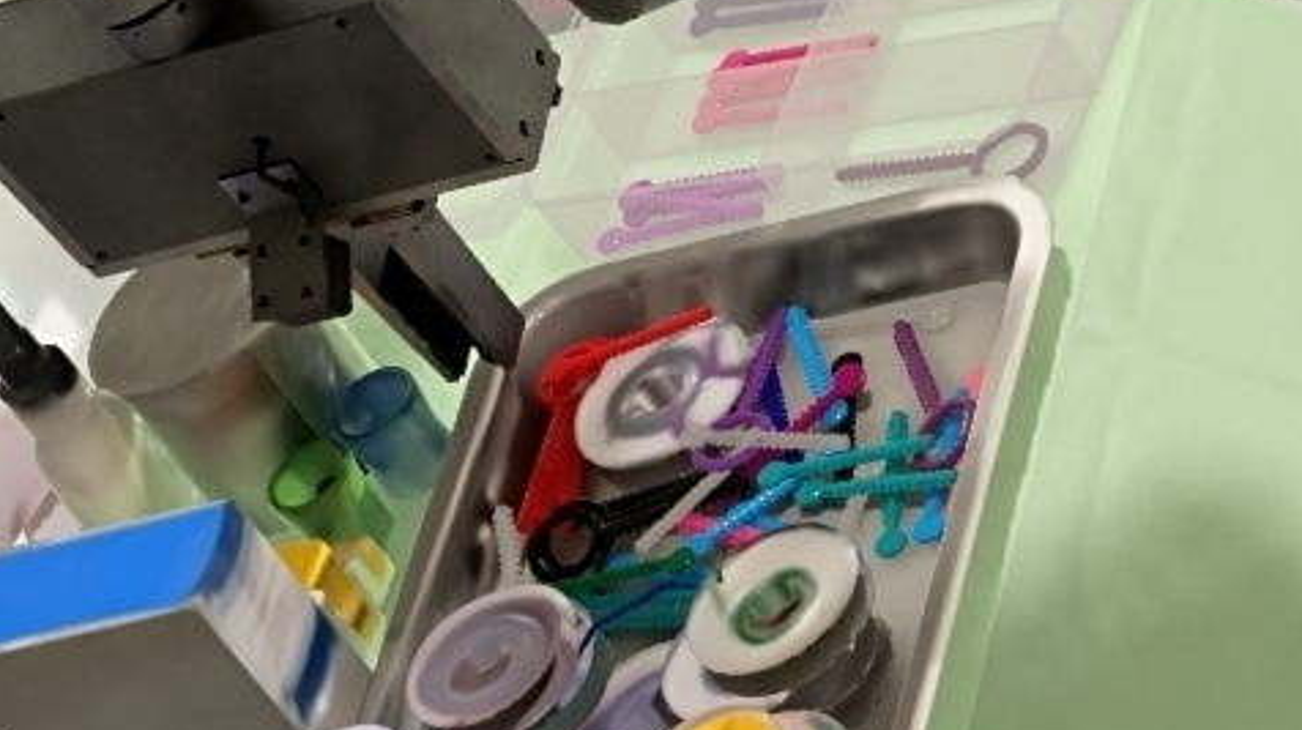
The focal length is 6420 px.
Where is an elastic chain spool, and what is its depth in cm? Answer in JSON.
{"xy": [764, 627], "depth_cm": 189.2}
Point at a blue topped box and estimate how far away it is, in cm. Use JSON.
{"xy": [102, 660], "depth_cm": 196.9}
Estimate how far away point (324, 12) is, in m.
1.866
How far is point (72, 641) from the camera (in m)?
1.965
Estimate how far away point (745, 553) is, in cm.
191.8
